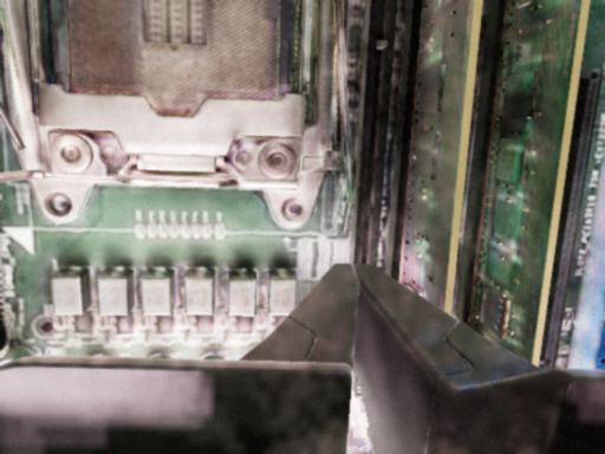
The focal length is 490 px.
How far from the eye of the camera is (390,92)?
122mm

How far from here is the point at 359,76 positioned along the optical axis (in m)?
0.12

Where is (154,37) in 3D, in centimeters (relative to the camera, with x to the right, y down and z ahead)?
(-3.4, -4.4, 11.3)

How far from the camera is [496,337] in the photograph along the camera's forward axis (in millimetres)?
118

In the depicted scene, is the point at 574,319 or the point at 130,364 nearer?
the point at 130,364

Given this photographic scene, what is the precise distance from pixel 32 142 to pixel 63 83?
16 mm

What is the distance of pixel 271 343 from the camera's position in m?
0.07

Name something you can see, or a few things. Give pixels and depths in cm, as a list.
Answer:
- ram module (425, 177): 10.7 cm

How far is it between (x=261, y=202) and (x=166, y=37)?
0.04 m

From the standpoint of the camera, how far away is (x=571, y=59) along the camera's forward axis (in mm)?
91

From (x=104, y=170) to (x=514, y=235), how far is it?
3.74 inches

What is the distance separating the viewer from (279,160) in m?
0.12

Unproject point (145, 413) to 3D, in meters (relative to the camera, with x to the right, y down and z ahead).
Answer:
(-0.011, 0.013, 0.035)

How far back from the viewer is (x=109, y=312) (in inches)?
4.71

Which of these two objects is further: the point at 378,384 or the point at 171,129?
the point at 171,129

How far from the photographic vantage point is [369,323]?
0.286 feet

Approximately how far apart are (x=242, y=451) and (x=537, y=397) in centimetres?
2.3

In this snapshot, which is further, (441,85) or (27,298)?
(27,298)
